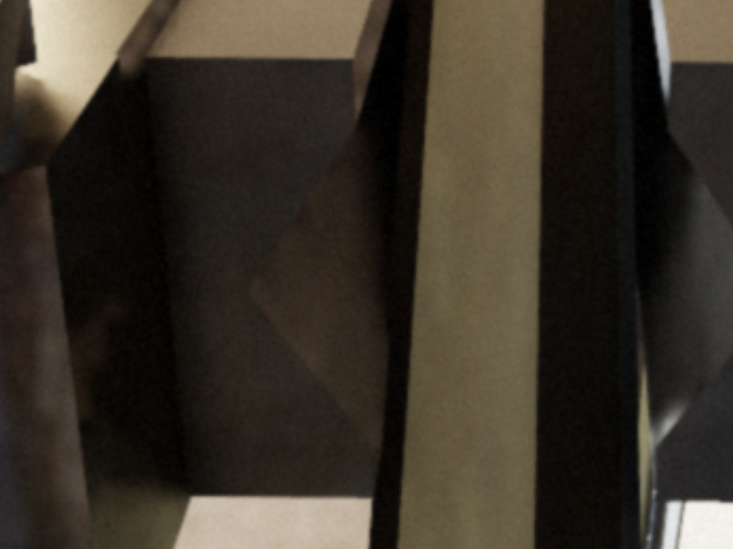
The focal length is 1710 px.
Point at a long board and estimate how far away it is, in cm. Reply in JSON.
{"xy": [531, 180], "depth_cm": 8.1}
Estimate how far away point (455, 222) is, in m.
0.079
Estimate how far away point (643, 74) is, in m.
0.101
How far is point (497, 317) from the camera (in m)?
0.076
